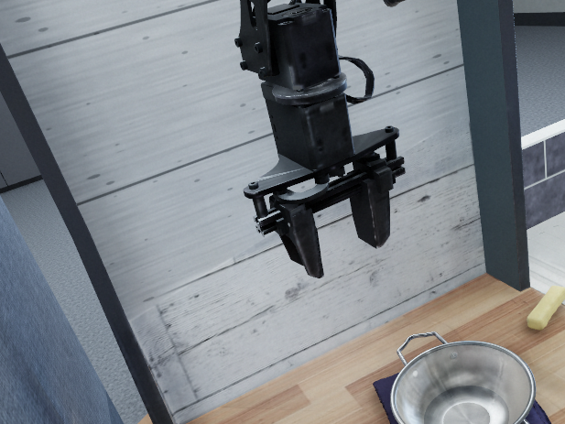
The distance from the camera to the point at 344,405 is 0.433 metres.
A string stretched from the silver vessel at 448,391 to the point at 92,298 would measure 1.889 metres.
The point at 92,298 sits 2.090 metres from the camera.
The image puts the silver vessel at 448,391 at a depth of 0.401 metres.
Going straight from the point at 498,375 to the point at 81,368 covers 0.459 metres.
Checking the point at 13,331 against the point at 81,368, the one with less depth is the point at 13,331.
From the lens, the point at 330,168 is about 0.306 metres away.
